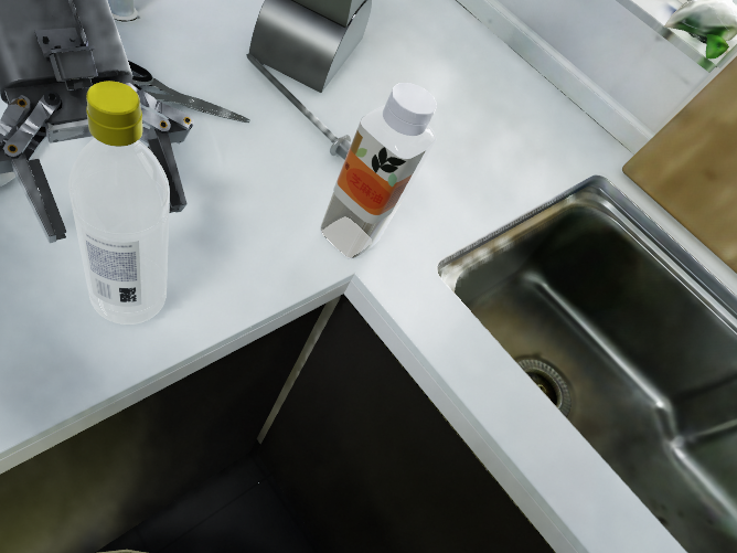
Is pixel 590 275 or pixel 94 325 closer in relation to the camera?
pixel 94 325

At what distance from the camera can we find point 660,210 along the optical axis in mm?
835

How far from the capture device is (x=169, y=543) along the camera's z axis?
3.356 ft

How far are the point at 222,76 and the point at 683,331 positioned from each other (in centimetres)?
74.5

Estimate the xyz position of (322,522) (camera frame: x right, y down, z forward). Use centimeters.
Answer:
(-9.3, 48.9, 97.4)

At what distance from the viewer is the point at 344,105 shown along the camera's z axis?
28.68 inches

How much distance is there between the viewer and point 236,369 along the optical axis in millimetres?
613

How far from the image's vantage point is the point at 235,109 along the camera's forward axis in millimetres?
649

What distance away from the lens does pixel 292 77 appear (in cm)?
72.0

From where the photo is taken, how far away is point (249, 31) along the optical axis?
29.76 inches

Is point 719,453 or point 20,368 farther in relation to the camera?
point 719,453

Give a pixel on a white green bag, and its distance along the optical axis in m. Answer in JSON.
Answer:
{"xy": [705, 20], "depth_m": 0.811}

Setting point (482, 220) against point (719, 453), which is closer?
point (482, 220)

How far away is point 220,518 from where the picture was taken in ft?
3.58

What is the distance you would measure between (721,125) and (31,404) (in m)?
0.88

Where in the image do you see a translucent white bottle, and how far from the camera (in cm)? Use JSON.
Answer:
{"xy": [111, 248], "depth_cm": 34.2}

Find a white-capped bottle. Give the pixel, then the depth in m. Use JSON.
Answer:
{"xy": [377, 159], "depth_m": 0.470}

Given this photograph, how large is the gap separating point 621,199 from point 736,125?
0.15m

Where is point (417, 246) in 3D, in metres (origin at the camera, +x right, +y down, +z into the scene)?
(0.053, -0.032, 0.616)

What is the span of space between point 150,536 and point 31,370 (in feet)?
2.71
